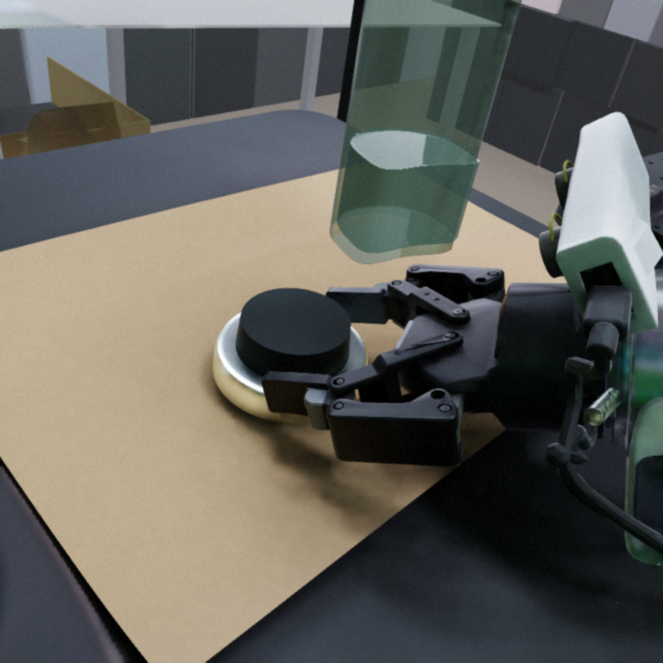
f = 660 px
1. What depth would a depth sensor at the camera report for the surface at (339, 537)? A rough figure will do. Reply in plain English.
From the viewpoint of this photo, the surface at (339, 537) is 29 centimeters away.
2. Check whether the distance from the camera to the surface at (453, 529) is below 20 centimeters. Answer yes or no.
no
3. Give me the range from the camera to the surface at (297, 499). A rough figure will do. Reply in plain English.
The estimated depth of the surface at (297, 499) from the camera is 31 centimeters.
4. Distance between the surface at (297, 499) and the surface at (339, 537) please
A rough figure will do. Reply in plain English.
The estimated distance from the surface at (339, 537) to the surface at (297, 499) is 3 centimeters.
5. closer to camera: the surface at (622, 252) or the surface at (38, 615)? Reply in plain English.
Between the surface at (622, 252) and the surface at (38, 615), the one closer to the camera is the surface at (622, 252).
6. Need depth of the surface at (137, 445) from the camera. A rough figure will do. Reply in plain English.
Along the camera's viewing axis, the surface at (137, 445) is 33 centimeters out.
